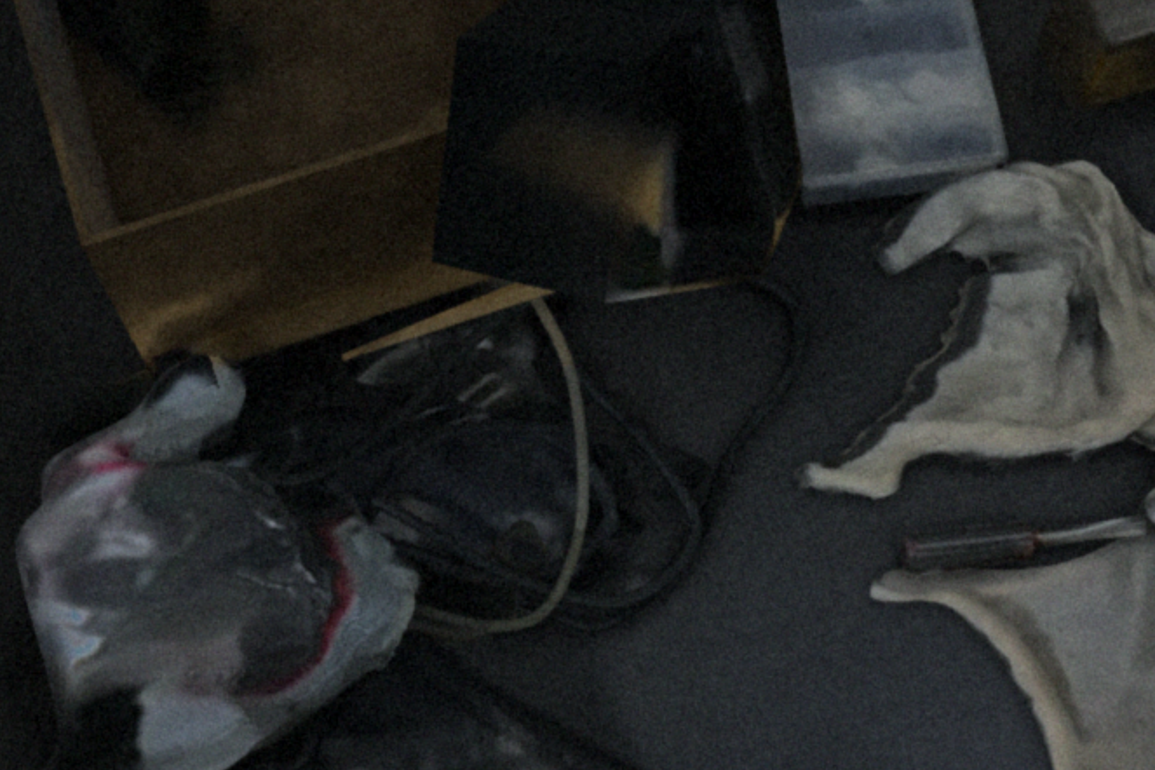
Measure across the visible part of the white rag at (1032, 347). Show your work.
Physical span ≈ 15.7 cm
Opposite edges: (1011, 160), (1045, 454)
Span in the image = √((1045 - 1011)² + (454 - 160)²) = 296 px
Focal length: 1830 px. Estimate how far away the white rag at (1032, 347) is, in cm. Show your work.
Depth = focal length × physical span / span in the image = 1830 × 15.7 / 296 = 97.1 cm
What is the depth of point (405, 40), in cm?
98.2
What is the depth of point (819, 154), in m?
0.955
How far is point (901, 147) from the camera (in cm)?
95.3
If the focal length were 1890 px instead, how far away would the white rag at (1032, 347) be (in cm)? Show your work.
Depth = focal length × physical span / span in the image = 1890 × 15.7 / 296 = 100.2 cm
